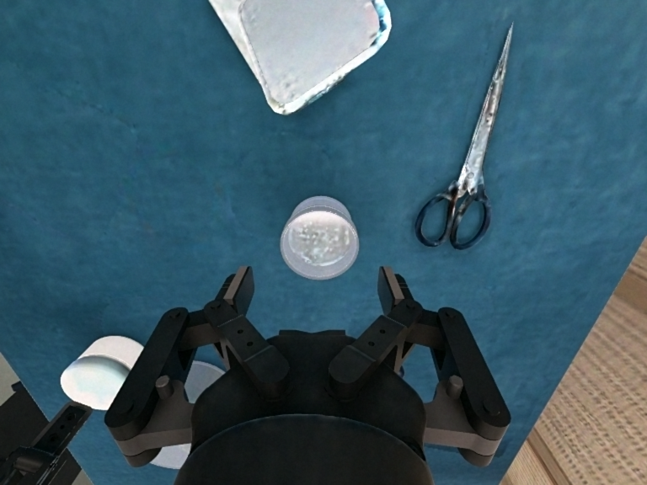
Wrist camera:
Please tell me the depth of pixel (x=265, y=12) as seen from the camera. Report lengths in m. 0.136 m.
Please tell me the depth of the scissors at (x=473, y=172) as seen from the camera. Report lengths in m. 0.228 m.
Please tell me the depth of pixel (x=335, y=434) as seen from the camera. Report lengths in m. 0.063 m.
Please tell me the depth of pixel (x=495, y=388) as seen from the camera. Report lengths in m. 0.100 m.
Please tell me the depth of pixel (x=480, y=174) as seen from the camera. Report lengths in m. 0.228 m.
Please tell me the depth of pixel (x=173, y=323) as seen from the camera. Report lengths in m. 0.130 m.
